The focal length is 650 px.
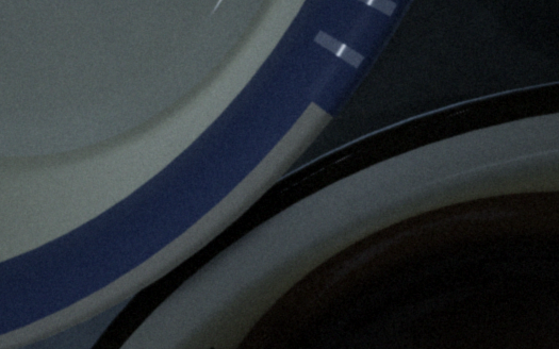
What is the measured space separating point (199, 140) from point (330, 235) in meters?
0.039

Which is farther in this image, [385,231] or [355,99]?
[355,99]

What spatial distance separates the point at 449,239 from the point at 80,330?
168mm

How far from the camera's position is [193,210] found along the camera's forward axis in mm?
147

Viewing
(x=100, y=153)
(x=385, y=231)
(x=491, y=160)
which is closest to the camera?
(x=491, y=160)

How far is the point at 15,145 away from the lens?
0.926 ft

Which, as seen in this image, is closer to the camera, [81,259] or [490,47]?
[81,259]

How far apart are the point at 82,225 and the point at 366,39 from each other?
0.086 meters

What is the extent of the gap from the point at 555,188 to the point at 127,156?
14.6 centimetres

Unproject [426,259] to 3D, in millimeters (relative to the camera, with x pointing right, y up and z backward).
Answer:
(59, -34, -266)

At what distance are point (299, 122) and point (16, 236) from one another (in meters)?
0.100

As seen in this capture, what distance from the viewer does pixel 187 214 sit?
0.148m

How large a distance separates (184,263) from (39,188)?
10.5 cm

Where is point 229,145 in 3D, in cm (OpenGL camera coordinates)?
(-1.1, 0.7, -14.8)

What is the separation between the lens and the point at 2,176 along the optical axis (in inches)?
10.42

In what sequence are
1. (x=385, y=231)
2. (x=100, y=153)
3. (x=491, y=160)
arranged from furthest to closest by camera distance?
(x=100, y=153)
(x=385, y=231)
(x=491, y=160)

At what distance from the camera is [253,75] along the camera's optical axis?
6.27 inches

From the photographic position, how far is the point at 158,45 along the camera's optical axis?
275mm

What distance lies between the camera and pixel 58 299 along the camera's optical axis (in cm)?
15.3

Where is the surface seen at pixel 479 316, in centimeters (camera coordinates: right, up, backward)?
(8.1, -5.8, -27.0)

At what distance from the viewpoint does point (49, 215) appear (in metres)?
0.200

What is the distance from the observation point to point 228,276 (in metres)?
0.158

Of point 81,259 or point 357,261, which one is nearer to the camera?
point 81,259
